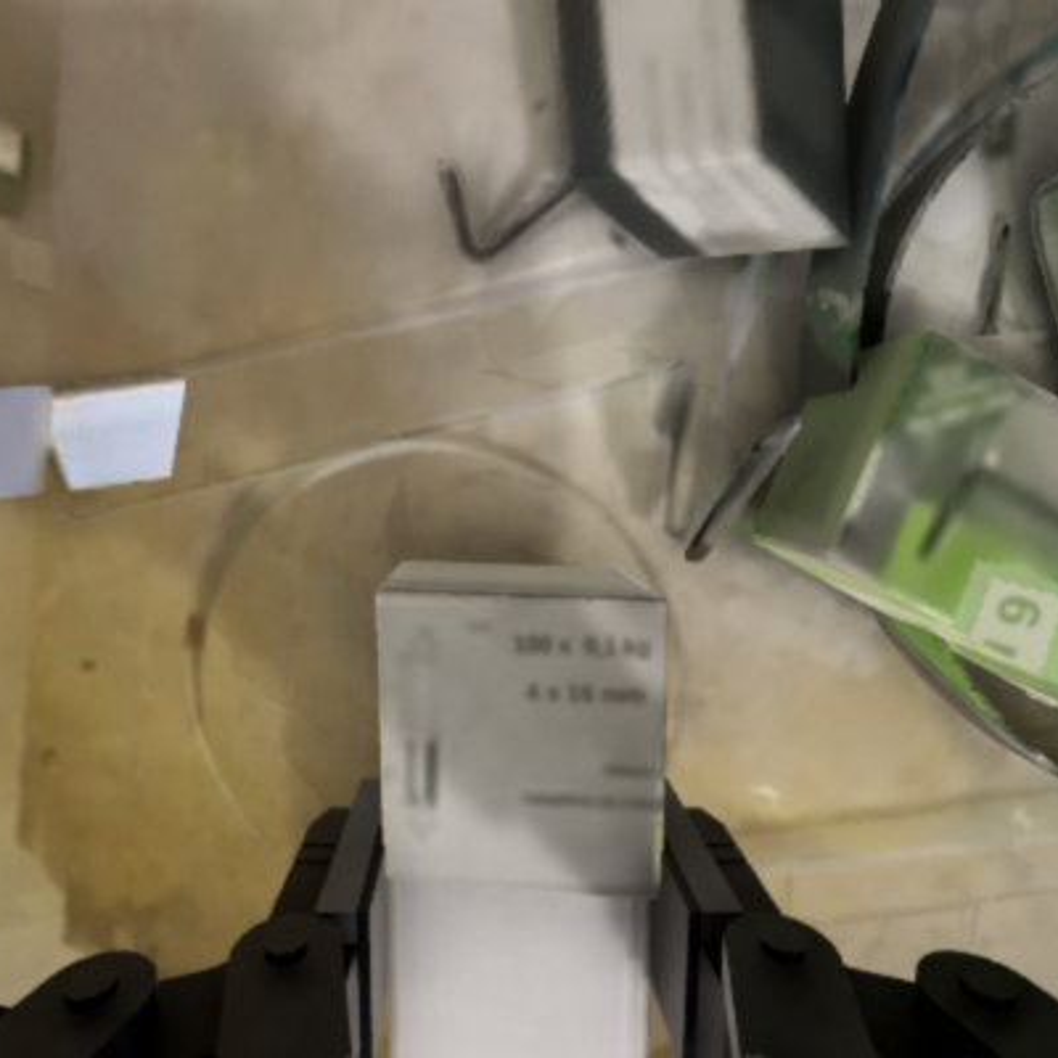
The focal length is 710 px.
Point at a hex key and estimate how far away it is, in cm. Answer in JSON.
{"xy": [506, 231], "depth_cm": 13.4}
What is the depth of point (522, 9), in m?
0.133
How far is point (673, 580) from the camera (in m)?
0.144
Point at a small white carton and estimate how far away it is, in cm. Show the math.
Location: (535, 739)
Endpoints: (384, 809), (663, 809)
Span in pixels = 663 - 384 = 279 px
Real span ≈ 3.8 cm
Distance = focal length × real span / span in pixels = 710 × 3.8 / 279 = 9.7 cm
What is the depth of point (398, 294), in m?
0.139
